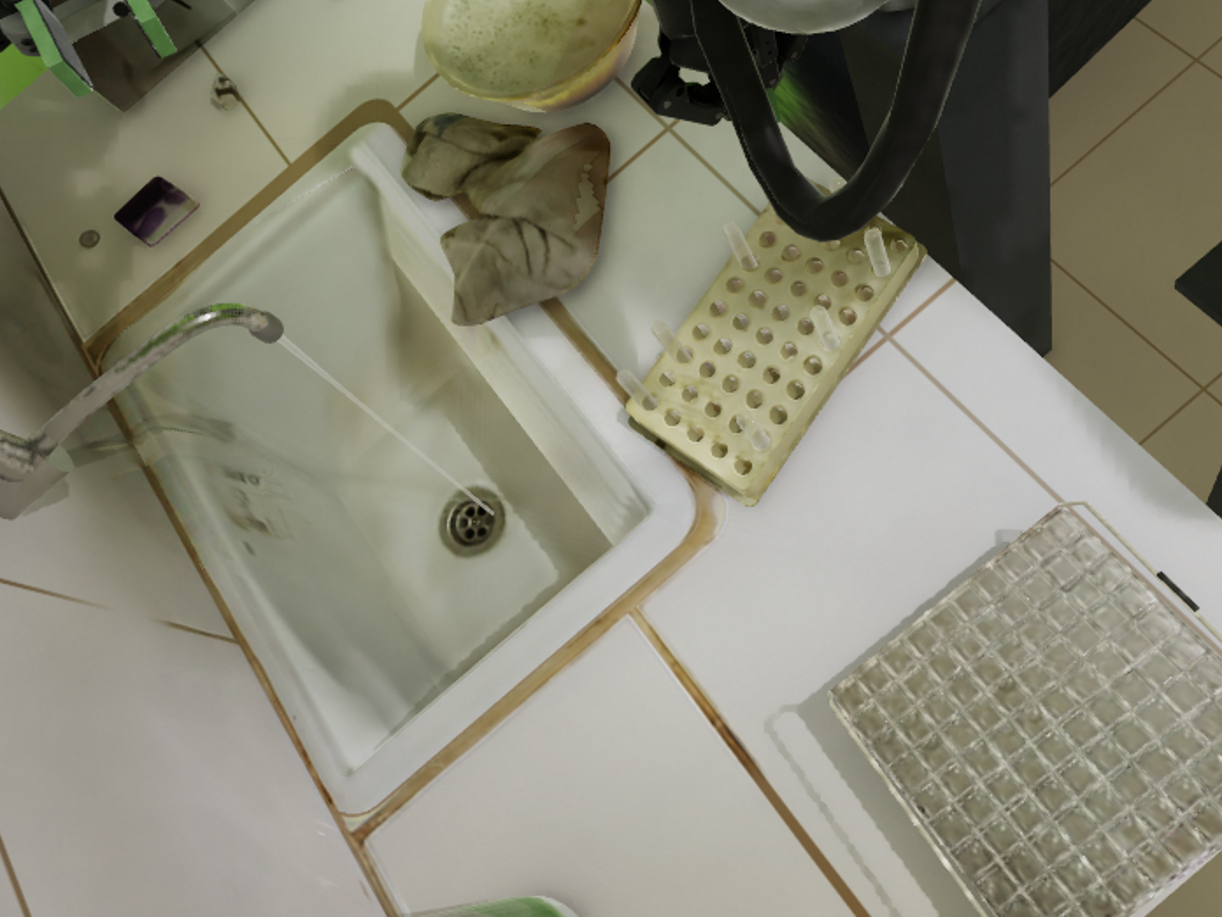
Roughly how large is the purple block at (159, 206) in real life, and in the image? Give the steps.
Actual size ≈ 5.9 cm
Edge pixels: (132, 234), (179, 187)
Size in pixels = √((179 − 132)² + (234 − 187)²) = 66 px
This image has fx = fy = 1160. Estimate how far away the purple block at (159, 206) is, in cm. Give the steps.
Depth = focal length × actual size / size in pixels = 1160 × 5.9 / 66 = 103.7 cm
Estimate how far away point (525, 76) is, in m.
0.936
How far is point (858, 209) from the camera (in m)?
0.502
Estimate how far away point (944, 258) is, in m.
1.365
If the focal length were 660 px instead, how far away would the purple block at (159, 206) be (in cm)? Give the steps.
Depth = focal length × actual size / size in pixels = 660 × 5.9 / 66 = 59.0 cm
